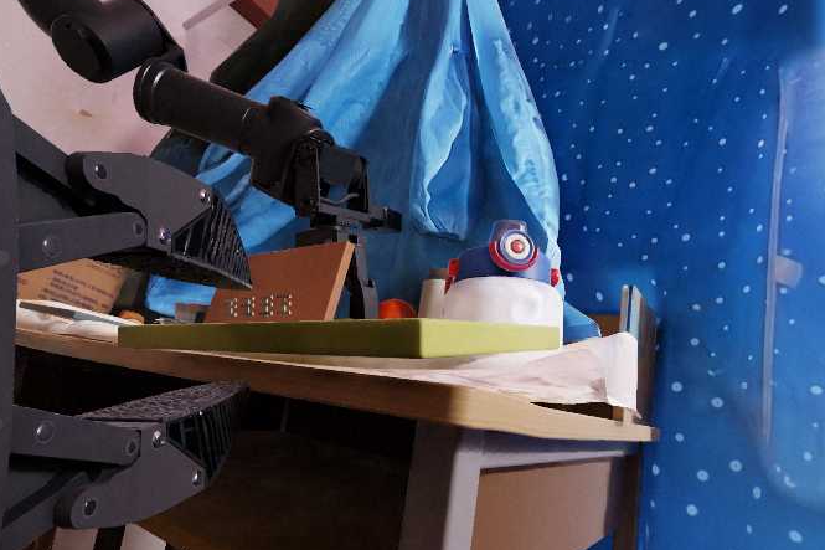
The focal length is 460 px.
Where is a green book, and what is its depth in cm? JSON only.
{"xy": [285, 338], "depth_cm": 17.2}
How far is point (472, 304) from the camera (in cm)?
39.8
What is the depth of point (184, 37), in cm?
145.3
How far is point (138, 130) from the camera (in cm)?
135.0
